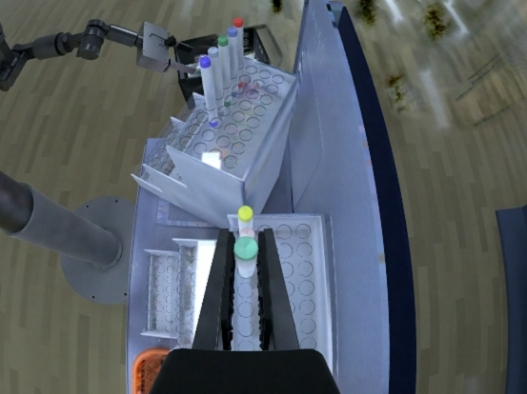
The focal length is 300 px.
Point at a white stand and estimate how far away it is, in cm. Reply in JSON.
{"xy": [239, 165], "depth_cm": 28.5}
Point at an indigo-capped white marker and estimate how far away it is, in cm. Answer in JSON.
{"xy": [204, 64], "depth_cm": 25.8}
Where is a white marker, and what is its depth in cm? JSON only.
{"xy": [248, 247], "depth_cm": 11.7}
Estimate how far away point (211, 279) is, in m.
0.10
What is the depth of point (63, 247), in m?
0.81
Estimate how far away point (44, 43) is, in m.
0.66
